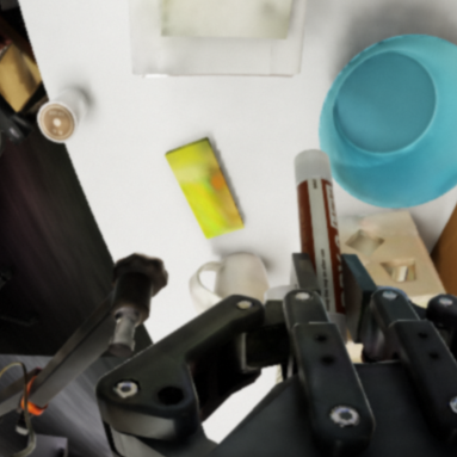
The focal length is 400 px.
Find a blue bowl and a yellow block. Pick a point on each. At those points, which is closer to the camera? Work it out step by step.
Blue bowl: pixel (420, 96), depth ≈ 38.7 cm
Yellow block: pixel (185, 166), depth ≈ 43.5 cm
Depths: 38.7 < 43.5
Closer: blue bowl
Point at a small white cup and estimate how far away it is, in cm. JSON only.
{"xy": [59, 129], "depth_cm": 37.0}
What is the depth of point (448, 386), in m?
0.076
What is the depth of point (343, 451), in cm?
6.5
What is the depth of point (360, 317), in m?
0.135
